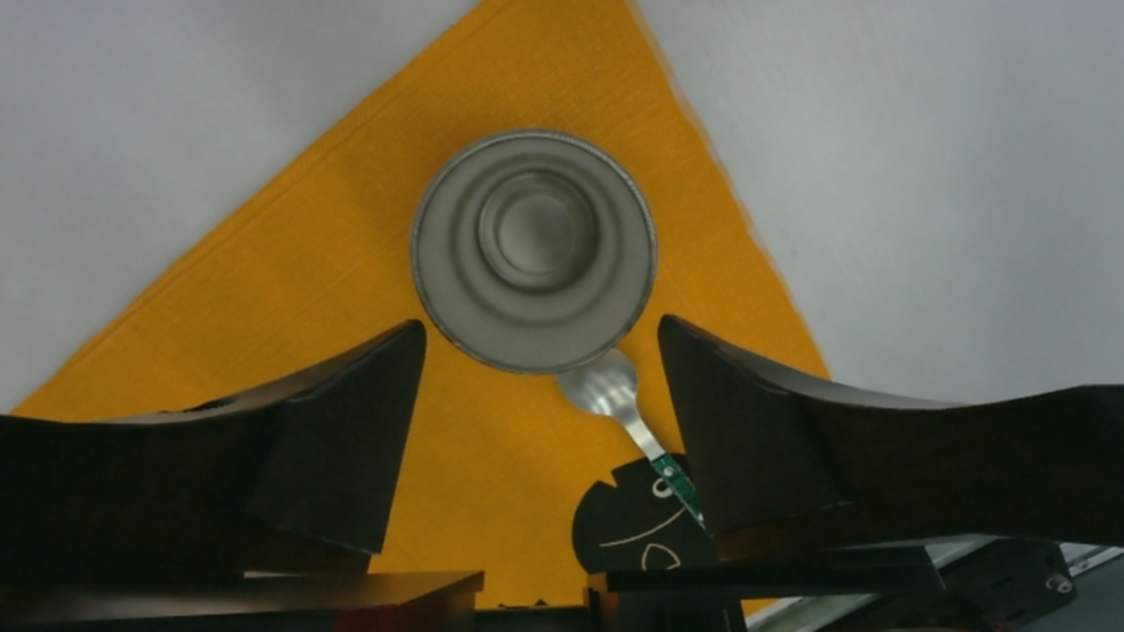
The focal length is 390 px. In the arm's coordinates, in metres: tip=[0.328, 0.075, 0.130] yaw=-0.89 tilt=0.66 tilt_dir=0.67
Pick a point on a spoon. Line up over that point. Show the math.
Spoon: at (597, 395)
Where the gripper would land: (540, 274)
Gap right in the image ≈ 0.032 m
Gap up in the image ≈ -0.072 m
Image right, in the arm's axes = (cos(yaw), sin(yaw)) = (cos(-0.89), sin(-0.89)) = (0.629, -0.777)
Image up, in the arm's axes = (-sin(yaw), cos(yaw)) = (0.777, 0.629)
Move = gap right × image right + gap up × image up = 0.032 × (0.629, -0.777) + (-0.072) × (0.777, 0.629) = (-0.036, -0.070) m
Goal = tip + move = (0.328, 0.075) + (-0.036, -0.070) = (0.292, 0.005) m
Distance to move = √((-0.036)² + (-0.070)²) = 0.079 m
Lined up before moving (within 0.02 m)? 0.079 ≥ 0.02, so no
